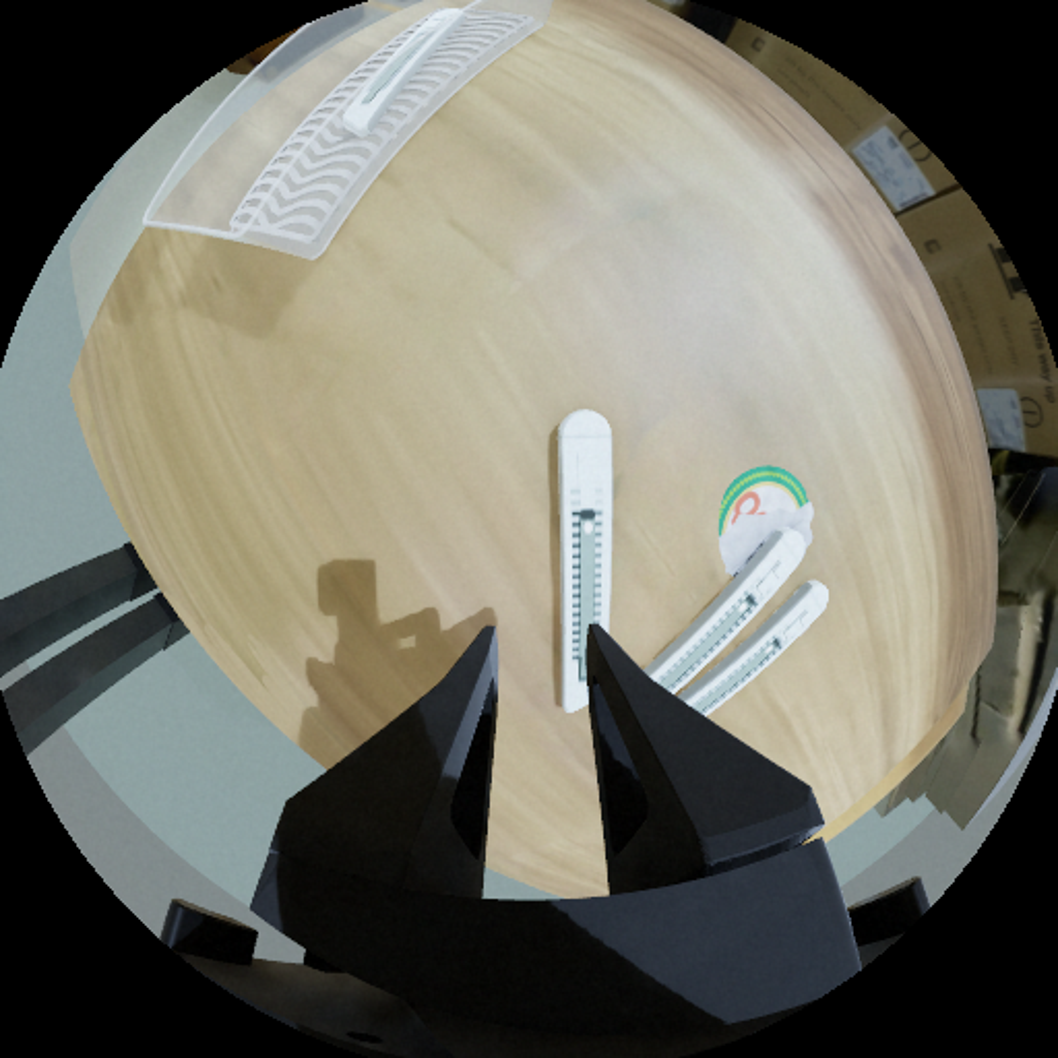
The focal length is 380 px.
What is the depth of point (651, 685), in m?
0.07
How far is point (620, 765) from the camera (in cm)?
8.0
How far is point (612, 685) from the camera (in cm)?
7.2
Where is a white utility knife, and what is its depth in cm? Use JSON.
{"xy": [579, 554], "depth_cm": 16.7}
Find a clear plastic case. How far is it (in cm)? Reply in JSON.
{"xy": [364, 135], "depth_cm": 9.5}
